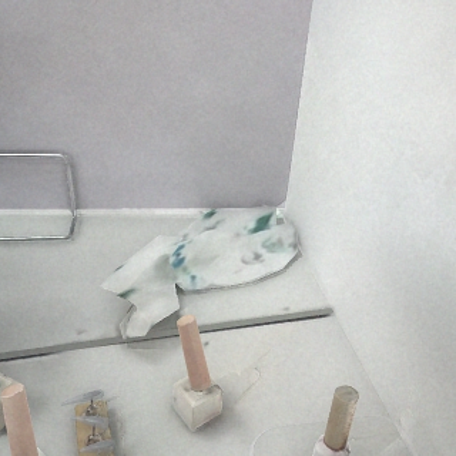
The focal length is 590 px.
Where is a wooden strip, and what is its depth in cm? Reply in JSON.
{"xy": [87, 419], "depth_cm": 40.7}
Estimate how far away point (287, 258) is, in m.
0.615
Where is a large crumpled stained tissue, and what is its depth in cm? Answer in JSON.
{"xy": [217, 244], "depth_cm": 60.4}
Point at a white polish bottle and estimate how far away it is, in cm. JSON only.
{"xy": [194, 402], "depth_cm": 43.0}
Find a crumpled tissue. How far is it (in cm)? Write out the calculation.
Pixel: (147, 308)
Opposite edges: (125, 315), (179, 306)
Size in pixels = sqrt((179 - 125)^2 + (315 - 306)^2) = 55 px
True size ≈ 4.8 cm
Distance from the camera = focal length * true size / size in pixels = 590 * 4.8 / 55 = 51.5 cm
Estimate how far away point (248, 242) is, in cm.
61.7
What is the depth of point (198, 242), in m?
0.595
